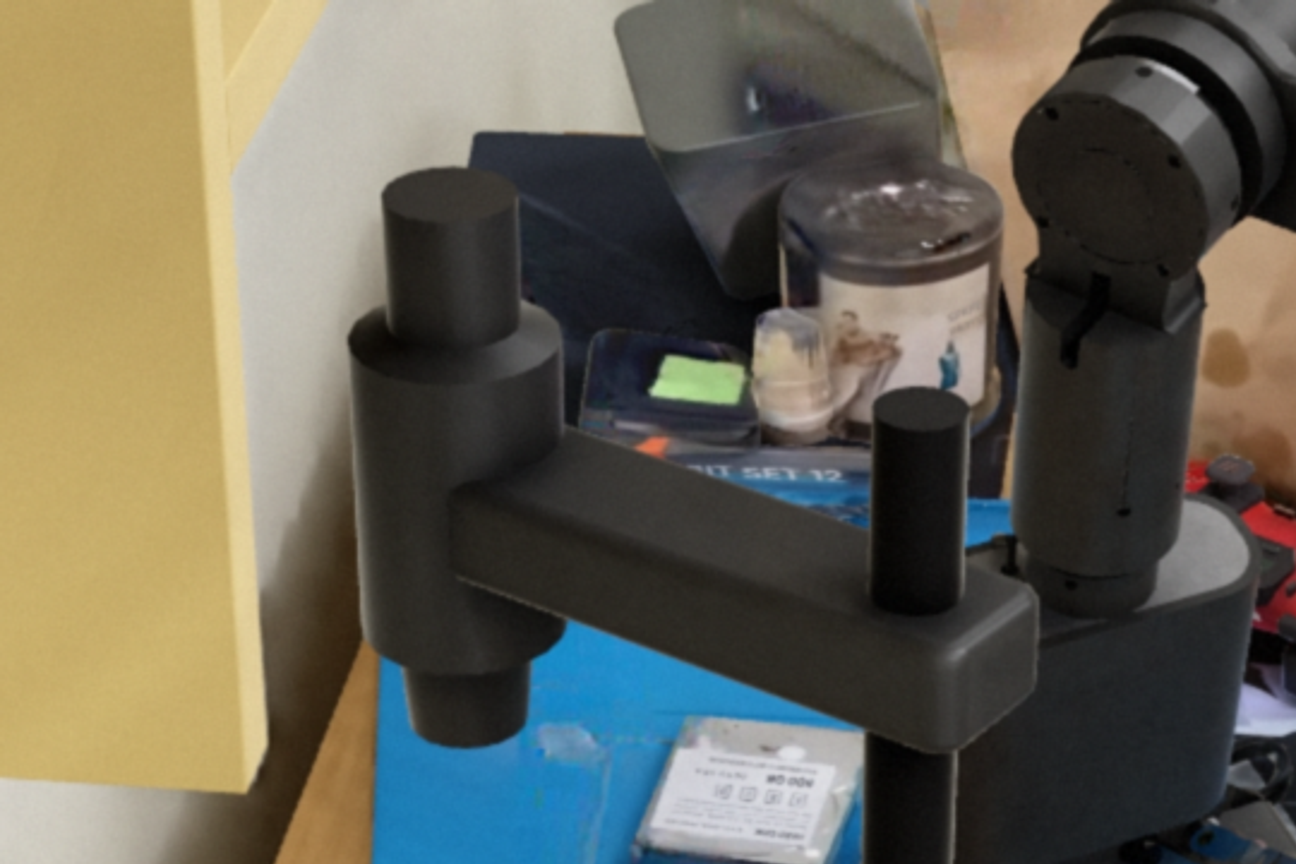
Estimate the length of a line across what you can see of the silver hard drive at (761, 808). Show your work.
True size ≈ 7.3 cm
Edges: (653, 794), (849, 821)
Size in pixels = √((849 - 653)² + (821 - 794)²) = 198 px
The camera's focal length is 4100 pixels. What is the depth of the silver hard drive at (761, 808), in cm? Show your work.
Depth = focal length × true size / size in pixels = 4100 × 7.3 / 198 = 151.2 cm
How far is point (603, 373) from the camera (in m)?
1.770
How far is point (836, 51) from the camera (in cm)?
181.6
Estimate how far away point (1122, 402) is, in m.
1.053
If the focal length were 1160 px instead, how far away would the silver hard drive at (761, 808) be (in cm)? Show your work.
Depth = focal length × true size / size in pixels = 1160 × 7.3 / 198 = 42.8 cm
